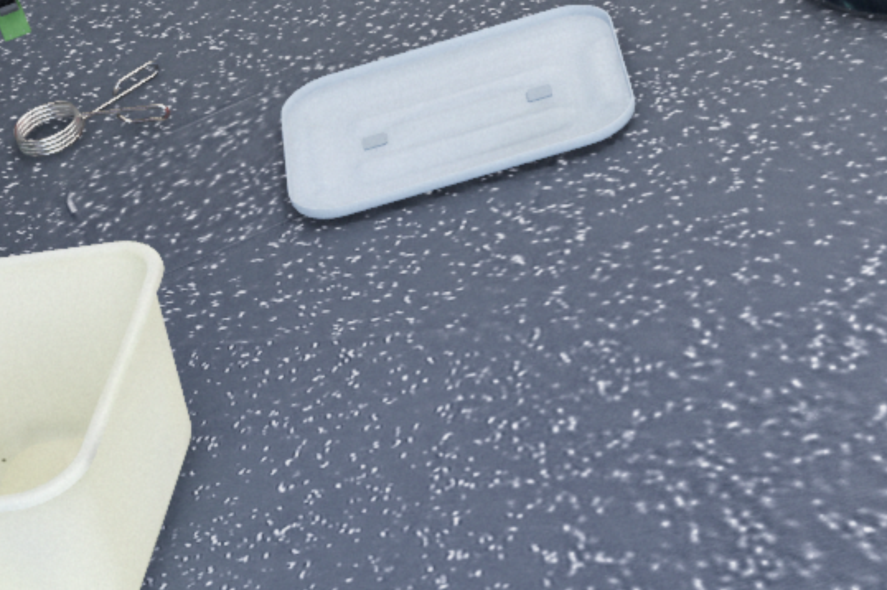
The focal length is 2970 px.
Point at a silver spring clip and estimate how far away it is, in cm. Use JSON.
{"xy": [70, 137], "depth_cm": 255.1}
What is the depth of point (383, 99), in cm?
246.5
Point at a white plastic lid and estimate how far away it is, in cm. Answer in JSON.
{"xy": [348, 157], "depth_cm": 240.6}
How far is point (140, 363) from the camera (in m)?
2.047
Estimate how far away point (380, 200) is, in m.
2.320
